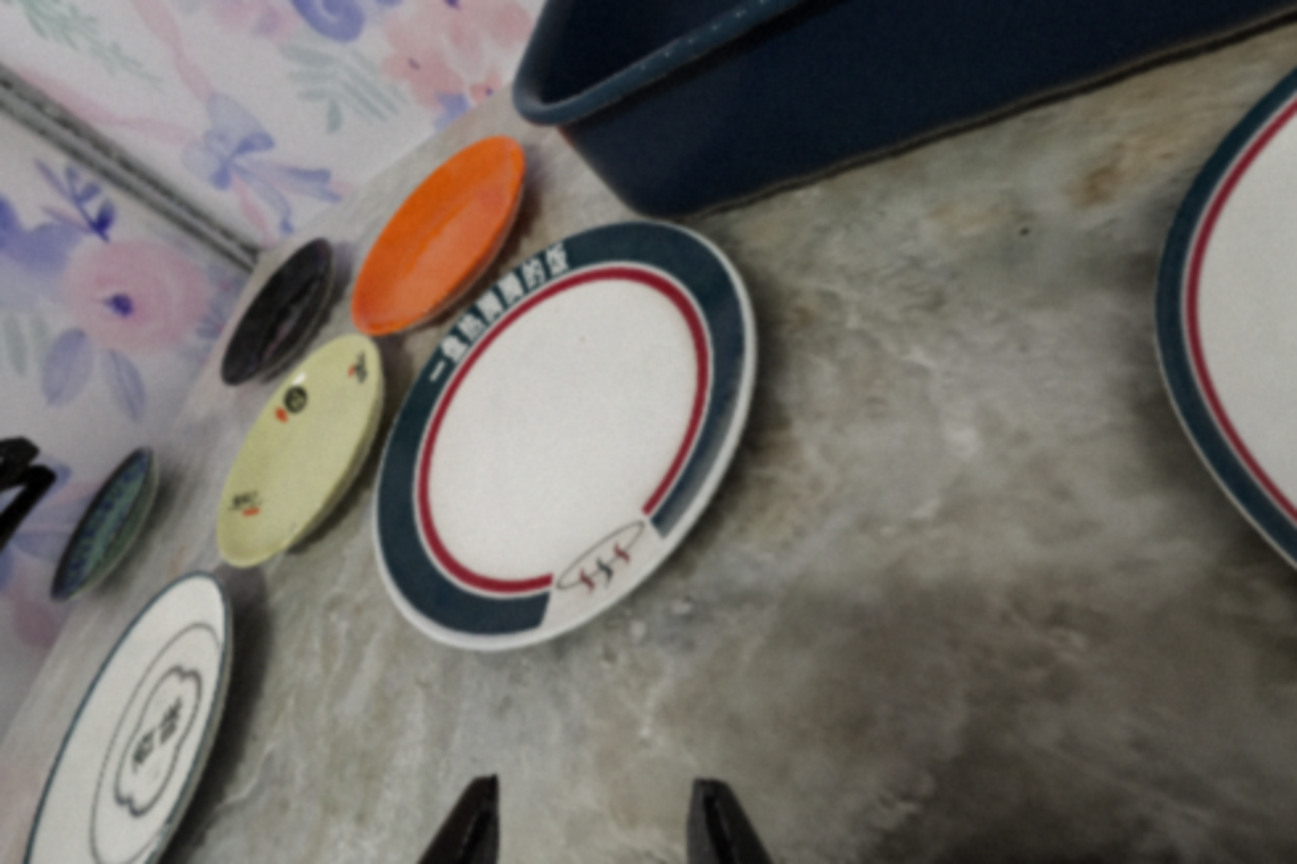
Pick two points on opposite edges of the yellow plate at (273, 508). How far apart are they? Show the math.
Real size ≈ 14.7 cm
Edges: (229, 562), (375, 344)
Size in the image = √((375 − 229)² + (562 − 344)²) = 262 px
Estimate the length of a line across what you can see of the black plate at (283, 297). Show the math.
Real size ≈ 14.5 cm
Edges: (234, 385), (329, 242)
Size in the image = √((329 − 234)² + (385 − 242)²) = 172 px
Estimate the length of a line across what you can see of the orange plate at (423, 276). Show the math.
Real size ≈ 14.7 cm
Edges: (362, 332), (520, 148)
Size in the image = √((520 − 362)² + (332 − 148)²) = 243 px
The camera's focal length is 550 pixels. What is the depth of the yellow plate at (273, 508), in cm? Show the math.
Depth = focal length × real size / size in the image = 550 × 14.7 / 262 = 30.9 cm
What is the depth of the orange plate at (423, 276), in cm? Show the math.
Depth = focal length × real size / size in the image = 550 × 14.7 / 243 = 33.3 cm
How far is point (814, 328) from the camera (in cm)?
17.6
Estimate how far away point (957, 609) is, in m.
0.12
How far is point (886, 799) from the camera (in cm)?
11.6
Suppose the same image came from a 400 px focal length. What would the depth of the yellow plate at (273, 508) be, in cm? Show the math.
Depth = focal length × real size / size in the image = 400 × 14.7 / 262 = 22.4 cm
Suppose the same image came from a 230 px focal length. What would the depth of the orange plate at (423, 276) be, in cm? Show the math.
Depth = focal length × real size / size in the image = 230 × 14.7 / 243 = 13.9 cm
